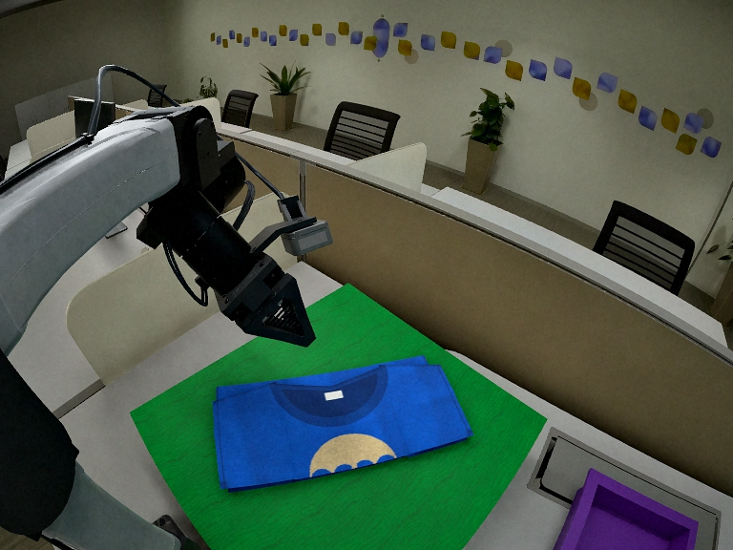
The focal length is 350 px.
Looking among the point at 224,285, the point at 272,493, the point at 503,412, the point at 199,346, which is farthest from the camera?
the point at 199,346

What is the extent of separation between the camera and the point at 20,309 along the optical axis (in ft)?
0.323

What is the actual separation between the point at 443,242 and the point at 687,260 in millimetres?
1214

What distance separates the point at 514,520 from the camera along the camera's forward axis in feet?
1.325

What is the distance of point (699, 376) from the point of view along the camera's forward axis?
377 millimetres

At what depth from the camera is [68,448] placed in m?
0.110

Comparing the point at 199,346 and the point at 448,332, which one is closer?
the point at 199,346

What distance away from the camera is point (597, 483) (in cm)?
38.8

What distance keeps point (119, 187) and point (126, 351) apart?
0.525m

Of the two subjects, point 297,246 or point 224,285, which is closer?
point 224,285

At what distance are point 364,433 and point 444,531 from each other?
16.1 cm

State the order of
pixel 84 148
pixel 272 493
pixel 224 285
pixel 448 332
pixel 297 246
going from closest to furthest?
pixel 84 148 → pixel 224 285 → pixel 297 246 → pixel 272 493 → pixel 448 332

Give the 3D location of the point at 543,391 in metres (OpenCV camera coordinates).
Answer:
(0.356, 0.235, 0.612)

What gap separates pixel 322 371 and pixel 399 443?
0.518ft

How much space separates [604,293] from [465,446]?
31.4 cm

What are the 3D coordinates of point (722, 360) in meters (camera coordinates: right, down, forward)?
(0.576, 0.138, 0.339)

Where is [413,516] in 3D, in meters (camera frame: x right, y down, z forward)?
(0.055, 0.280, 0.335)

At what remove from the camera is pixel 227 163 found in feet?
1.098

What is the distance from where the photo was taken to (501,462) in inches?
15.42

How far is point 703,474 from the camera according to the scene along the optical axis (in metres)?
0.403

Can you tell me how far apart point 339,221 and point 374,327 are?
281 mm

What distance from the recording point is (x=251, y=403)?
1.380 ft

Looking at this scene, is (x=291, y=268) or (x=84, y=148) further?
(x=291, y=268)
